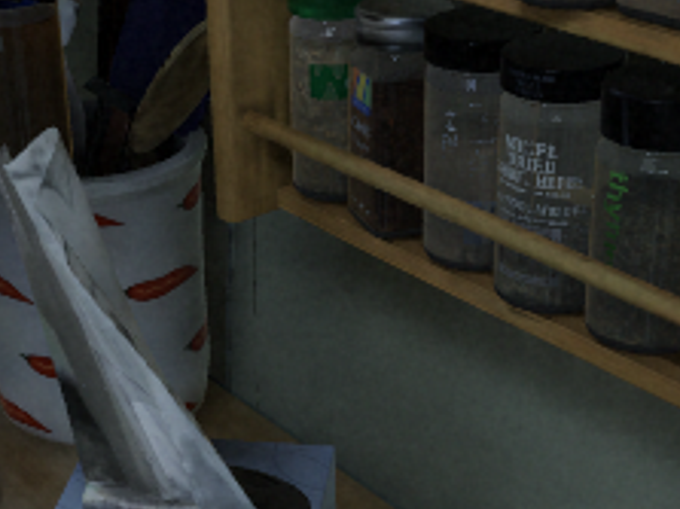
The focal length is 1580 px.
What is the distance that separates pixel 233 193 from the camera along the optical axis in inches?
30.48

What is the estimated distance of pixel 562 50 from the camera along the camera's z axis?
2.084 feet

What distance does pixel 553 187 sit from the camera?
634 mm

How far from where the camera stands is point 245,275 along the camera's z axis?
97.0cm

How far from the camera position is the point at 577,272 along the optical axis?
607 millimetres

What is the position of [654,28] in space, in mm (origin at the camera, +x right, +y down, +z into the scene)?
(109, -79, 576)

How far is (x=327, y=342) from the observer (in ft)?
3.008

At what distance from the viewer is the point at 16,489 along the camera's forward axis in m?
0.902

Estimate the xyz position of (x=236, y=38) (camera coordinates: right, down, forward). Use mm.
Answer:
(-49, -101, 743)

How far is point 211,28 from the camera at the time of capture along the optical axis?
2.440 ft

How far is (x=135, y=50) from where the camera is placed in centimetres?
93.1
